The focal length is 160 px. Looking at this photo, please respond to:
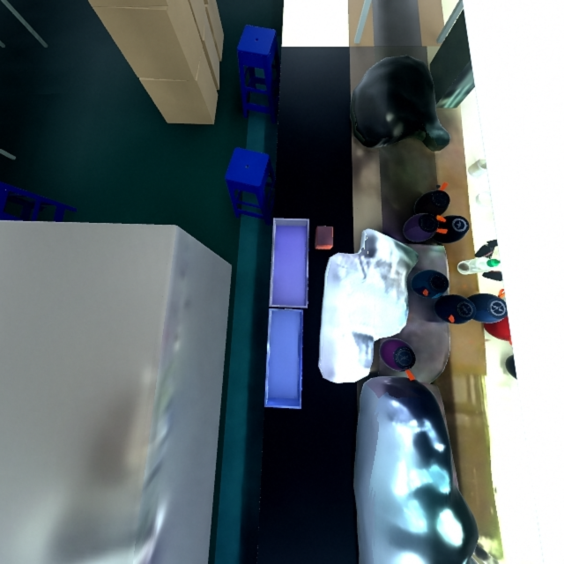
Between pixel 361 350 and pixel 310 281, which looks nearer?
pixel 361 350

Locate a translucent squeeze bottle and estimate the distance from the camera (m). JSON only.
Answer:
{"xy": [474, 266], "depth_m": 0.728}

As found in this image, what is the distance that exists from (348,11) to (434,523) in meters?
2.558

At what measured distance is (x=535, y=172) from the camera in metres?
0.193

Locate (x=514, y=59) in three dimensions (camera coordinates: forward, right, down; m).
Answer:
(0.215, 0.303, -0.290)

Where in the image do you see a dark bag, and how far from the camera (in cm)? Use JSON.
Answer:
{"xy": [384, 109], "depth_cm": 86.3}

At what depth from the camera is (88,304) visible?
0.814 meters

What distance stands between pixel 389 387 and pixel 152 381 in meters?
1.012

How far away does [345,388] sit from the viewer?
75.7 cm

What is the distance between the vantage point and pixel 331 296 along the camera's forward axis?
76.0 cm

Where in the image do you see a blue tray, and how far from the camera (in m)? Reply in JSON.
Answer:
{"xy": [289, 334], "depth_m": 0.790}

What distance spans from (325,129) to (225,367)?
2016 millimetres

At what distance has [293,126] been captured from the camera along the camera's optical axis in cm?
95.0

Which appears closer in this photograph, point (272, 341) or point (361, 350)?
point (361, 350)

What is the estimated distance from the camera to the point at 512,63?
0.709 ft

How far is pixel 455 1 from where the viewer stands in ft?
3.496

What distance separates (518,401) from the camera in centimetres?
74.5

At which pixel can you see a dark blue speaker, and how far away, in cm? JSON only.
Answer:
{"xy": [431, 284], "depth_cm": 71.7}

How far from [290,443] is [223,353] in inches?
41.11

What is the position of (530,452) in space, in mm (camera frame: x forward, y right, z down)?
(189, 285, 196)

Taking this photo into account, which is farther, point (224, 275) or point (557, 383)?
point (224, 275)
